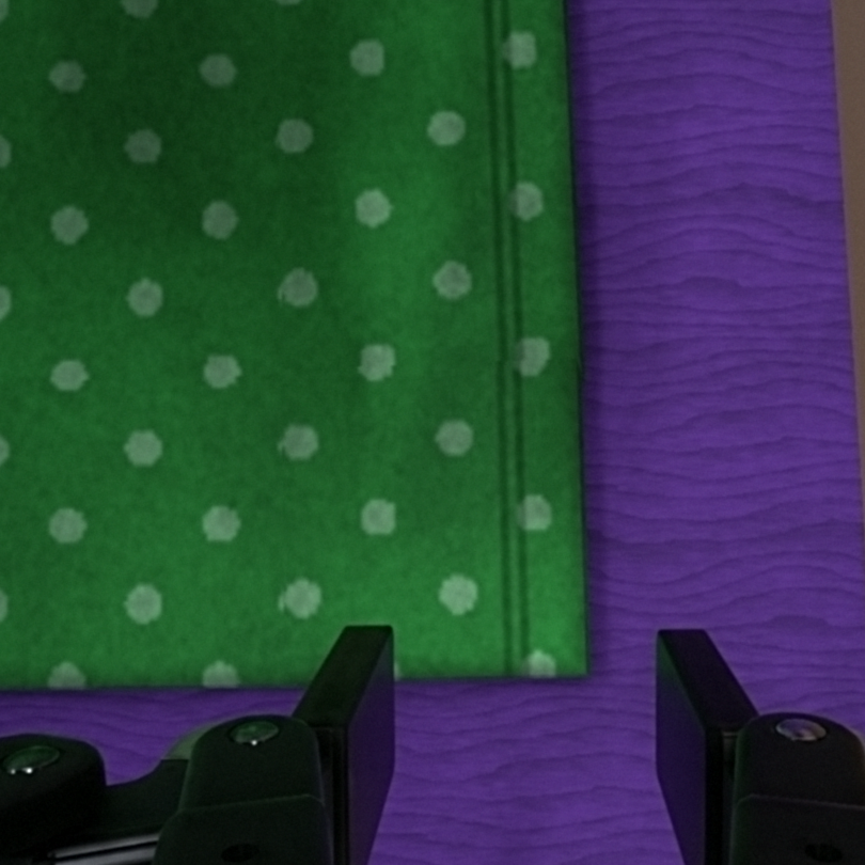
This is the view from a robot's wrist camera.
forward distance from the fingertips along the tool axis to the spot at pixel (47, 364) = 9 cm.
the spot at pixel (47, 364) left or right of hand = Left.
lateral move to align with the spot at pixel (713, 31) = 5 cm to the right.
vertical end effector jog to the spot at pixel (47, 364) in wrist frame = 5 cm up.
